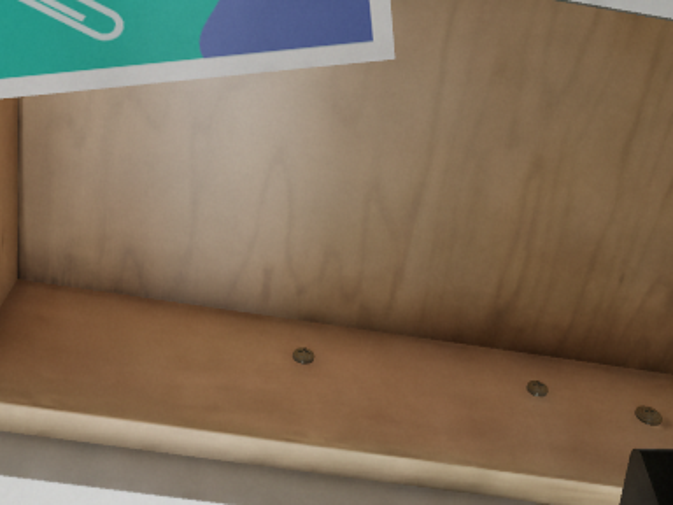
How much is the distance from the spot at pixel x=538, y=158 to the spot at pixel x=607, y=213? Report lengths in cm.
4.0

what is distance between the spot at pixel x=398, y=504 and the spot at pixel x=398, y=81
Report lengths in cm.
16.0

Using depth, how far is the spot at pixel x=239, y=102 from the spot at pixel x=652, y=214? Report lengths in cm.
17.7

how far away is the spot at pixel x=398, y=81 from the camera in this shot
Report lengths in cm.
36.3

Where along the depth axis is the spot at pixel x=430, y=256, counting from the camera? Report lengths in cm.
40.0

